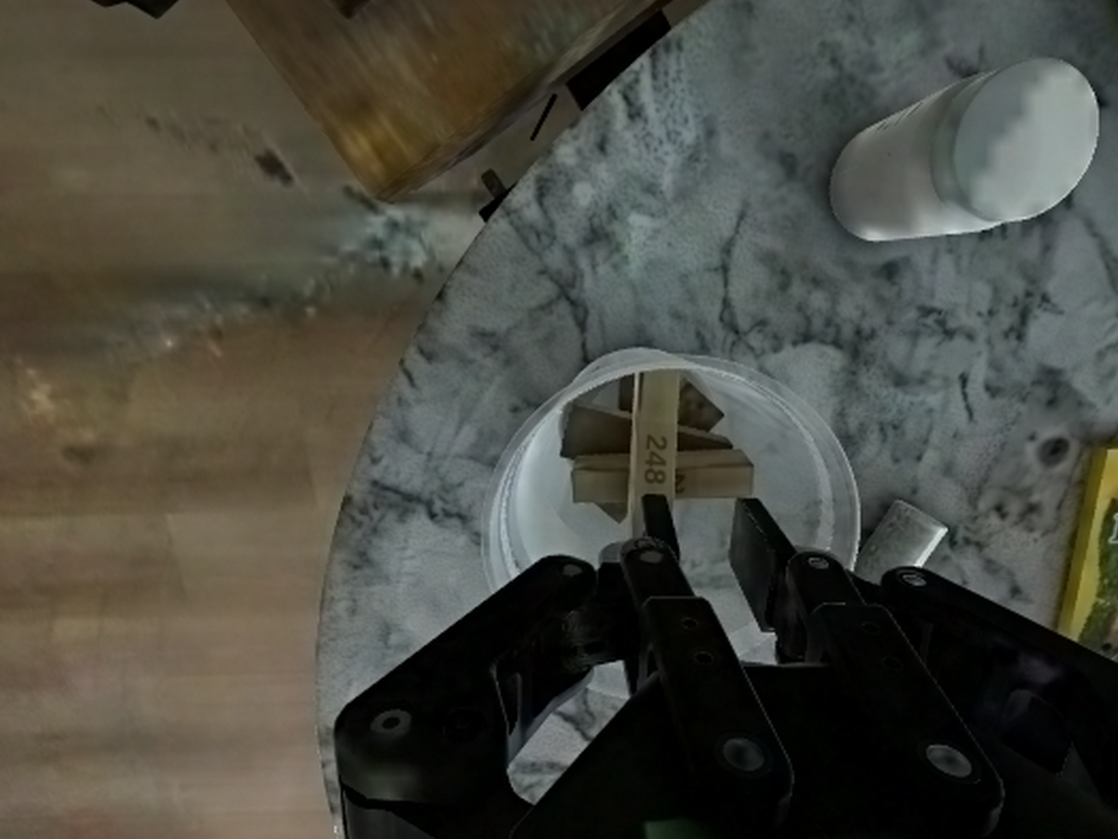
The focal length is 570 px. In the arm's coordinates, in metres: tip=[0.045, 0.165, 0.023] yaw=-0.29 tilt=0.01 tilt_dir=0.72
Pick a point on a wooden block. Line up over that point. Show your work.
Wooden block: pixel (586, 437)
Spot straight below the gripper: (660, 439)
Error right in the picture ~ -0.033 m
Error up in the picture ~ -0.001 m
Picture right, in the arm's axes = (cos(yaw), sin(yaw)) = (cos(-0.29), sin(-0.29)) = (0.958, -0.286)
Picture up, in the arm's axes = (-sin(yaw), cos(yaw)) = (0.286, 0.958)
Move = error right * picture right + error up * picture up = -0.033 * (0.958, -0.286) + (-0.001) * (0.286, 0.958) = (-0.032, 0.008) m
Goal = tip + move = (0.045, 0.165) + (-0.032, 0.008) = (0.013, 0.173) m
Length of the move = sqrt((-0.032)**2 + 0.008**2) = 0.033 m
Lined up before the move (within 0.02 m)? 0.033 >= 0.02, so no
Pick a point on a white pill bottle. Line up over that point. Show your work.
White pill bottle: pixel (880, 162)
Spot straight below the gripper: (660, 439)
Error right in the picture ~ 0.077 m
Error up in the picture ~ 0.117 m
Picture right, in the arm's axes = (cos(yaw), sin(yaw)) = (cos(-0.29), sin(-0.29)) = (0.958, -0.286)
Picture up, in the arm's axes = (-sin(yaw), cos(yaw)) = (0.286, 0.958)
Move = error right * picture right + error up * picture up = 0.077 * (0.958, -0.286) + 0.117 * (0.286, 0.958) = (0.107, 0.090) m
Goal = tip + move = (0.045, 0.165) + (0.107, 0.090) = (0.152, 0.255) m
Length of the move = sqrt(0.107**2 + 0.090**2) = 0.140 m
Lined up before the move (within 0.02 m)? 0.140 >= 0.02, so no
